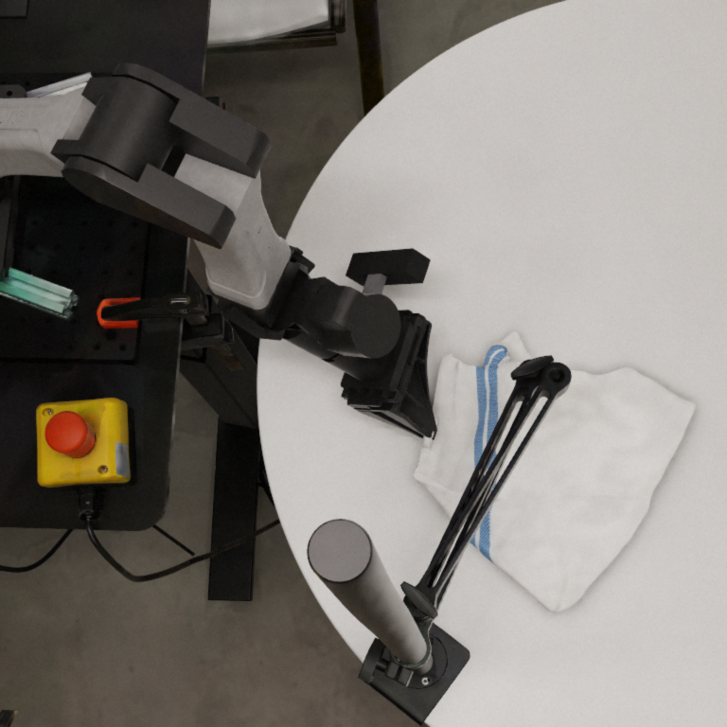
1. I want the one farther from the camera, the spot at pixel (594, 204) or the black clamp stand at pixel (345, 554). Tell me briefly.
The spot at pixel (594, 204), by depth.
2. From the viewpoint of this shot, is the yellow emergency stop box at pixel (69, 437) under 5.8 ft away? True or false?
True.
3. How far away from the viewer does the spot at pixel (449, 156) sit? Tell me briefly.
Somewhere near 4.7 ft.
4. What's the camera depth reading for the spot at pixel (490, 285)? Answer in a sentence.
I'd say 4.5 ft.
5. From the camera, how far is the spot at pixel (295, 412)? Tell me briefly.
About 4.4 ft.
6. Would the spot at pixel (389, 343) be farther from the viewpoint than the spot at pixel (194, 161)? True or false?
True.
7. What's the camera's distance to the spot at pixel (148, 226)? Answer in a sentence.
The depth is 4.1 ft.
8. I'd like to know the distance between the yellow emergency stop box at pixel (69, 437) and the black clamp stand at pixel (345, 554). Answer in a sentence.
That's roughly 2.0 ft.
